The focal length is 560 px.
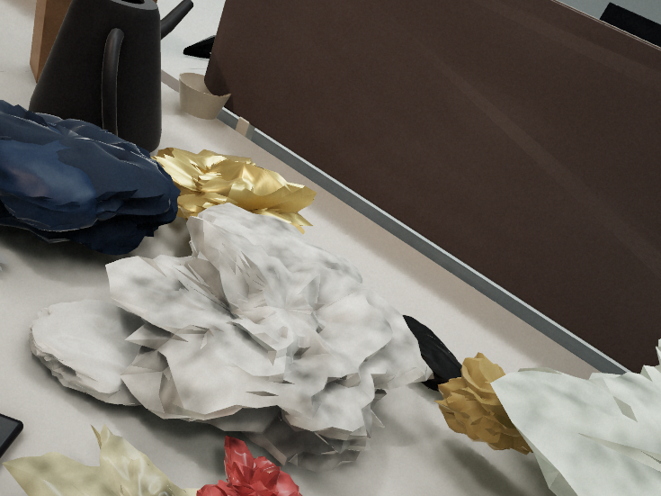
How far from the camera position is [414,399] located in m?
0.530

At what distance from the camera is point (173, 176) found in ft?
1.990

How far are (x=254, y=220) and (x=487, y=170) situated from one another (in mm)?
331

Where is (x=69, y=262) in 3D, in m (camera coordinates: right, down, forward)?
(-0.234, 0.013, 0.505)

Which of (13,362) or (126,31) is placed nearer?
(13,362)

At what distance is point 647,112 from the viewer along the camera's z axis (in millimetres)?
614

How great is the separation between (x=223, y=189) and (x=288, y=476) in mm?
308

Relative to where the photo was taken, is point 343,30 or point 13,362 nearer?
point 13,362

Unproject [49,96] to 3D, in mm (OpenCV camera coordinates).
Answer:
(-321, -173, 643)

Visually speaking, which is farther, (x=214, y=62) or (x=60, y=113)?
(x=214, y=62)

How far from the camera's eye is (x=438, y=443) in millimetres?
494

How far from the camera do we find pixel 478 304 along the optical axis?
0.728 m

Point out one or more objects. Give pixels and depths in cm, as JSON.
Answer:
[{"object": "white bag", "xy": [238, 296], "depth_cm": 44.1}, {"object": "blue bag", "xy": [106, 180], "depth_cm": 48.7}]

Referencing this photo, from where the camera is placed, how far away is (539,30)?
25.41 inches

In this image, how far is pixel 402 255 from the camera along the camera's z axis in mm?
761

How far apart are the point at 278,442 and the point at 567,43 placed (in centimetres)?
53.0

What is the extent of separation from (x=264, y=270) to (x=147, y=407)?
13.8cm

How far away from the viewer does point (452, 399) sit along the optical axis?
0.465m
